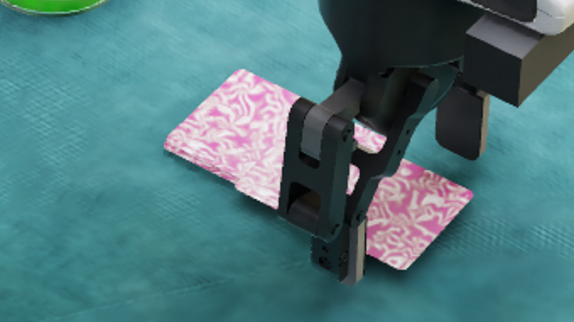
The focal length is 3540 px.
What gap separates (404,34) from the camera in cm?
137.1

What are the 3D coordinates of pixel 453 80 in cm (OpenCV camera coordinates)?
(6.8, -3.3, 145.0)

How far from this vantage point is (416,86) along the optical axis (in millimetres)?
1410

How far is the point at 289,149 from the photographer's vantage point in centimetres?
139.4

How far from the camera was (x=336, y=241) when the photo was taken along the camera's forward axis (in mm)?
1434

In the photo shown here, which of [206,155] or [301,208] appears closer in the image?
[301,208]

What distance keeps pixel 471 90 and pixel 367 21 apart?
127 millimetres

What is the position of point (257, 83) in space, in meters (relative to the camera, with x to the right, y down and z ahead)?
(-0.013, -0.034, 1.556)

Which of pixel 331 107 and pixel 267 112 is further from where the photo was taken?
pixel 267 112

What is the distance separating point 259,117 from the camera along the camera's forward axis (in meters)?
1.54

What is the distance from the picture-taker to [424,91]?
140.8cm

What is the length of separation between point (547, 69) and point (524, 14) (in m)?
0.03

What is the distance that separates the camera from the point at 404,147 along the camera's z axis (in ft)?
4.66

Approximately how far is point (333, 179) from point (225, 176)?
0.448 feet

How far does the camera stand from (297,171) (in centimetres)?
139.7

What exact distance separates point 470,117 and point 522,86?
6.48 inches

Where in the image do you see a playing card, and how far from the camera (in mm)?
[237,105], 1546 mm
